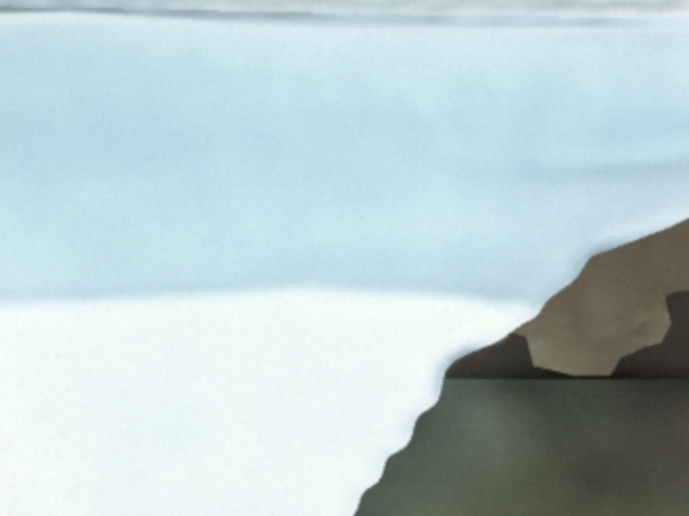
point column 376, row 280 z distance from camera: 0.095 m
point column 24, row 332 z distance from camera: 0.095 m
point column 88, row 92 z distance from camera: 0.088 m
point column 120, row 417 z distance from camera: 0.098 m
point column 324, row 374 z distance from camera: 0.098 m
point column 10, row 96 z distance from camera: 0.087 m
